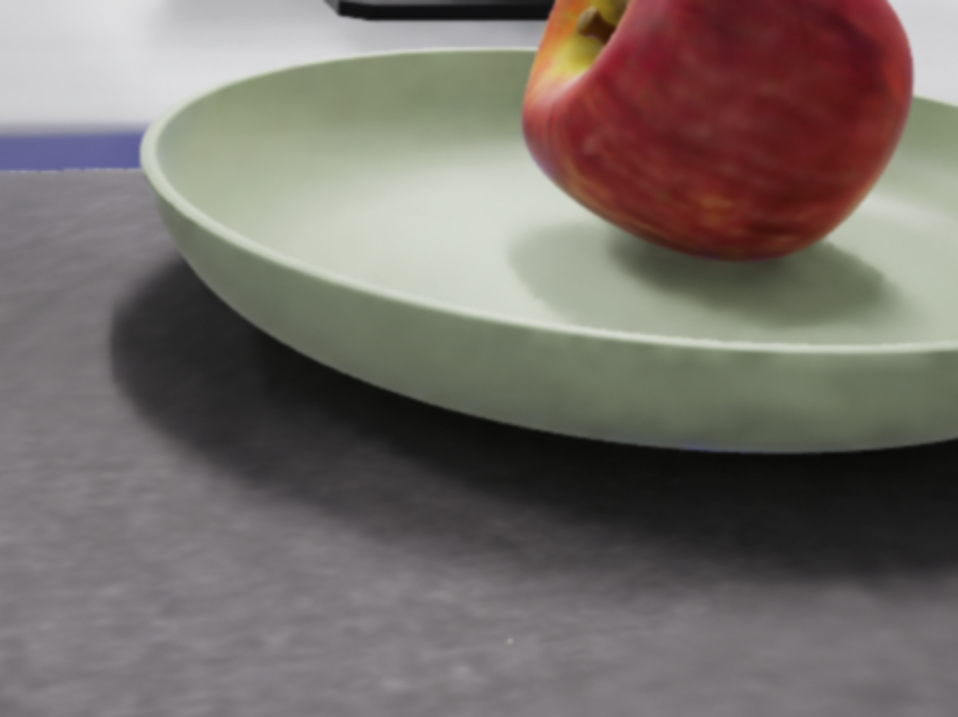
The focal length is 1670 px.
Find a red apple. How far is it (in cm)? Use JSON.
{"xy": [739, 153], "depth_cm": 30.3}
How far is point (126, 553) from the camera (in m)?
0.224
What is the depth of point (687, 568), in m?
0.226
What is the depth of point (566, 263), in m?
0.329
